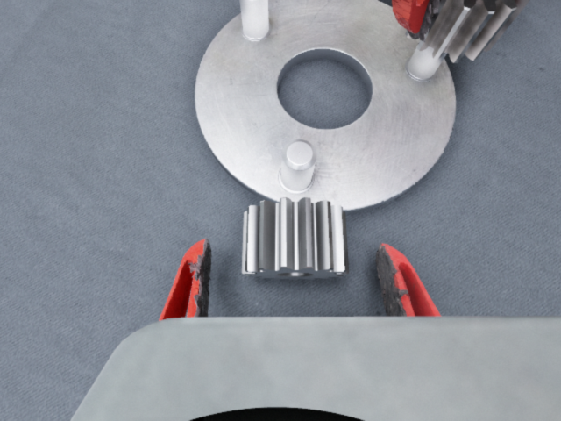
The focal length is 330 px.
Taking depth into account, the silver gear at column 271, row 253 and the spot at pixel column 92, row 217 are 99 millimetres apart.
The depth of the spot at pixel column 339, row 35 is 186 millimetres.
A straight line from the spot at pixel column 178, row 180 to the spot at pixel column 387, row 151 would be 106 millimetres long.
Measured from the camera, the farther of the silver gear at column 271, row 253 and the spot at pixel column 178, row 180 is the spot at pixel column 178, row 180.
In camera coordinates, the spot at pixel column 207, row 3 has a depth of 202 millimetres.
Depth-wise, the spot at pixel column 73, row 170 exceeds the spot at pixel column 292, row 206 by 44 millimetres.
The z-distance from the camera to the spot at pixel column 92, row 217 is 161 millimetres.
